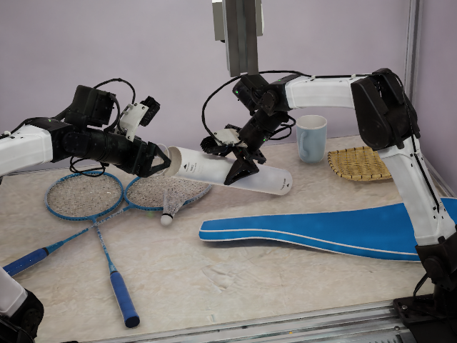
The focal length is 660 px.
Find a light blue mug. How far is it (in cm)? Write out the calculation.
Pixel: (313, 152)
Edges: (311, 115), (311, 163)
Apparent size = 163 - 115 = 48 px
Actual size ≈ 13.2 cm
Depth = focal length * actual size / apparent size = 660 * 13.2 / 48 = 181.5 cm
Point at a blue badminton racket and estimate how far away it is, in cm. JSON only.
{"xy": [127, 305], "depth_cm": 128.5}
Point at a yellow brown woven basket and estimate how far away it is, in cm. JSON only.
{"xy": [350, 158], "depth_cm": 175.0}
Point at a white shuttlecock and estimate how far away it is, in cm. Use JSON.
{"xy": [165, 221], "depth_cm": 154.8}
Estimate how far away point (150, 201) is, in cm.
166.8
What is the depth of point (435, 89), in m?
1.749
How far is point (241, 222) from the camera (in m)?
1.478
